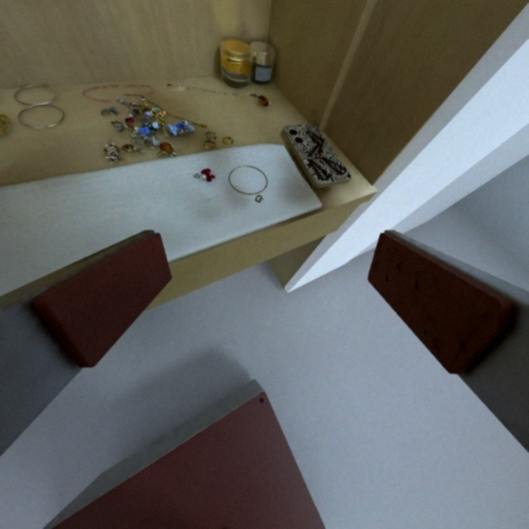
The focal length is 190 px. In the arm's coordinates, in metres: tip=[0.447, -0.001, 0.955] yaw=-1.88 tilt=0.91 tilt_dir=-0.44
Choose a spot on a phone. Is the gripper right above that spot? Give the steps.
Phone: at (303, 145)
Going straight down, the gripper lands at: (236, 341)
Gap right in the image ≈ 0.094 m
Gap up in the image ≈ 0.325 m
Image right, in the arm's axes = (cos(yaw), sin(yaw)) = (cos(-1.88), sin(-1.88)) = (-0.304, -0.953)
Image up, in the arm's axes = (-sin(yaw), cos(yaw)) = (0.953, -0.304)
Move = gap right × image right + gap up × image up = 0.094 × (-0.304, -0.953) + 0.325 × (0.953, -0.304) = (0.281, -0.188) m
Target = tip + move = (0.447, -0.001) + (0.281, -0.188) = (0.728, -0.189) m
Length of the move = √(0.281² + (-0.188)²) = 0.338 m
Lined up (within 0.02 m)? 0.338 ≥ 0.02, so no
